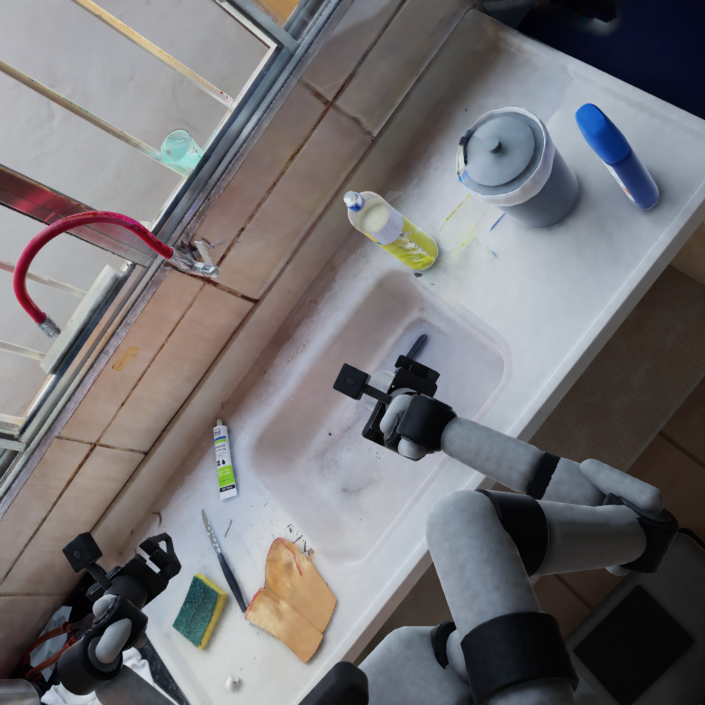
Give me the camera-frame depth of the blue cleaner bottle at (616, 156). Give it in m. Estimated at 1.13 m.
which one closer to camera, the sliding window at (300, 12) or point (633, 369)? The sliding window at (300, 12) is closer.
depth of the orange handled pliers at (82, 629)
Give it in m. The camera is 1.62 m from the orange handled pliers at (82, 629).
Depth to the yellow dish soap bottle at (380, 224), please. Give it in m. Maybe 1.31 m.
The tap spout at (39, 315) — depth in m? Estimated at 1.28 m.
